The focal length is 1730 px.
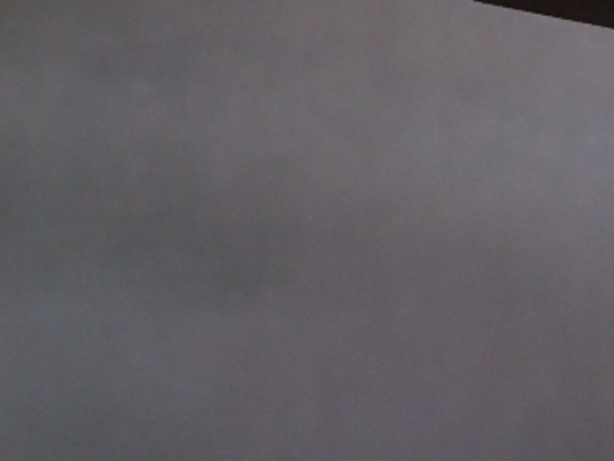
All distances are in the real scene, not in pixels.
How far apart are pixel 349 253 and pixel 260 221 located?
0.018m

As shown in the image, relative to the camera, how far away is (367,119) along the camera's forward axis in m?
0.299

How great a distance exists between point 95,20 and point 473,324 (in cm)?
8.8

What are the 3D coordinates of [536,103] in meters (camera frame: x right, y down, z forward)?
(0.043, -0.024, 0.322)

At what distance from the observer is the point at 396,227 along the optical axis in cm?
30.1

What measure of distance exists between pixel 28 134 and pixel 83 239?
18 millimetres

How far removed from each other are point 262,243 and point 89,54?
0.138 feet

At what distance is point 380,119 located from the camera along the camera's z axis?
30.1 cm

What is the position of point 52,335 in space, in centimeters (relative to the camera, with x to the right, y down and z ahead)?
(-3.8, 1.5, 26.2)

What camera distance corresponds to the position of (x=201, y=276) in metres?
0.277

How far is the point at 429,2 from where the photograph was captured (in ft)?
1.018

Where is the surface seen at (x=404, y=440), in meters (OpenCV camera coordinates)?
(0.017, 0.036, 0.297)

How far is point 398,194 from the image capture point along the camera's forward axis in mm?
302

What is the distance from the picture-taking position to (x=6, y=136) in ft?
0.856

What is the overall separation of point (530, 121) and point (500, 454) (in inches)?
2.43

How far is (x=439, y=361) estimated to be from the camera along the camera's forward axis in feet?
0.994

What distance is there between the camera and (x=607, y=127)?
33.2 centimetres
